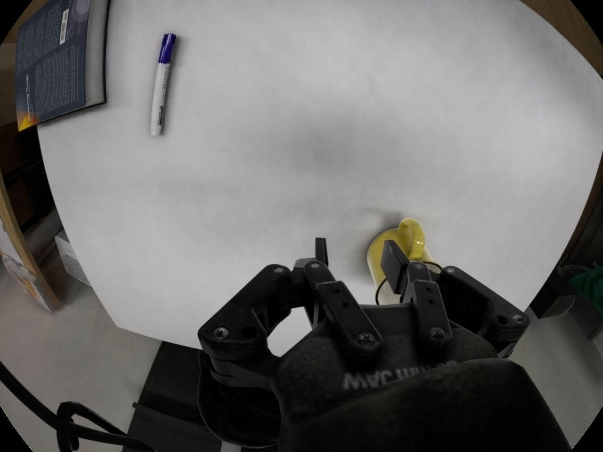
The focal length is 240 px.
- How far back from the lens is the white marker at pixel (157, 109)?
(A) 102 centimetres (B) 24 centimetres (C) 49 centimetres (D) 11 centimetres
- (B) 24 centimetres
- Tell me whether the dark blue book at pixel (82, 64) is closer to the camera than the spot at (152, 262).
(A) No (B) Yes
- (B) Yes
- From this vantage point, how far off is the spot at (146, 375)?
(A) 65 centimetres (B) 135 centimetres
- (A) 65 centimetres
